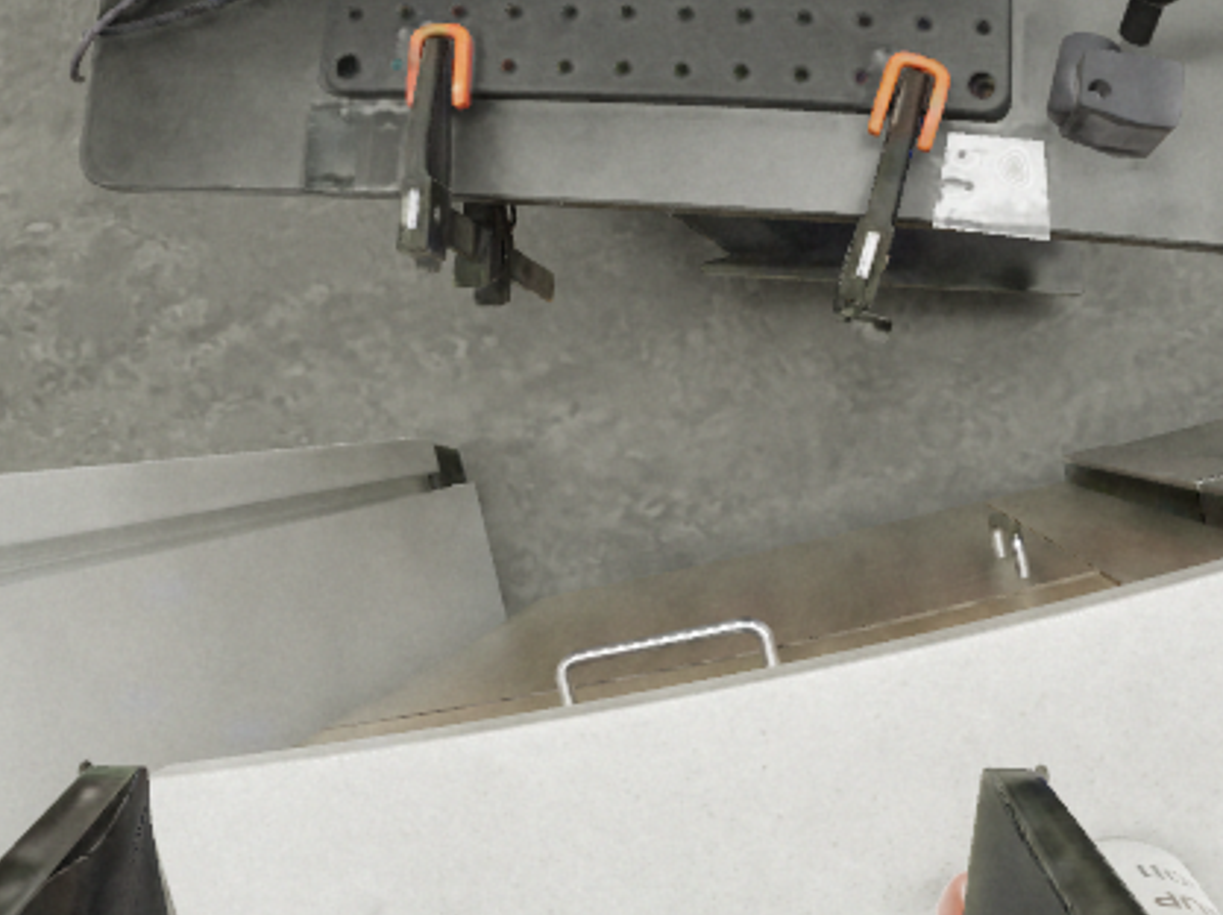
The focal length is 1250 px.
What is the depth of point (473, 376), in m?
1.40
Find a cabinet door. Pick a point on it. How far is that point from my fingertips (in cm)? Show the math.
Where the fingertips would meet: at (566, 818), depth: about 13.2 cm
Cabinet door: at (875, 593), depth: about 75.3 cm
Ahead = object depth - fingertip depth = 75.3 - 13.2 = 62.1 cm
Right of the fingertips: about 16.9 cm
Down from the fingertips: about 8.8 cm
Distance = sqrt(ahead^2 + right^2 + down^2) = sqrt(62.1^2 + 16.9^2 + 8.8^2) = 65.0 cm
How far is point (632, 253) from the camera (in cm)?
136.8
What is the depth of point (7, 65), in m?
1.53
